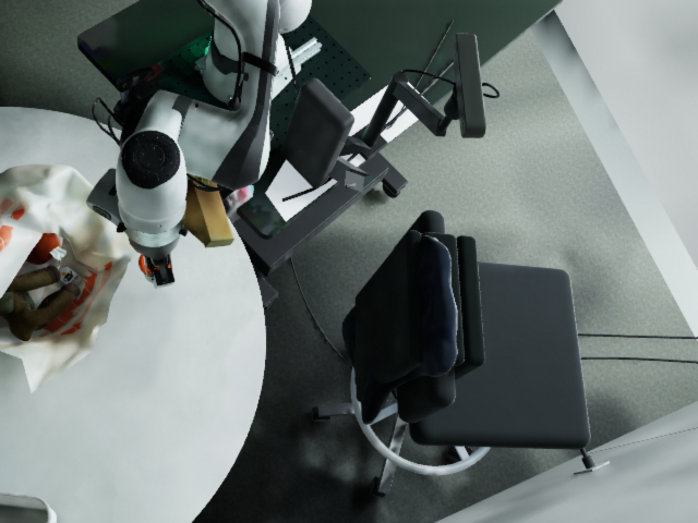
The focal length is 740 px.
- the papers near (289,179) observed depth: 1.6 m
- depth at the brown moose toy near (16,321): 1.2 m
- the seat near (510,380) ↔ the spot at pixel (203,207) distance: 0.9 m
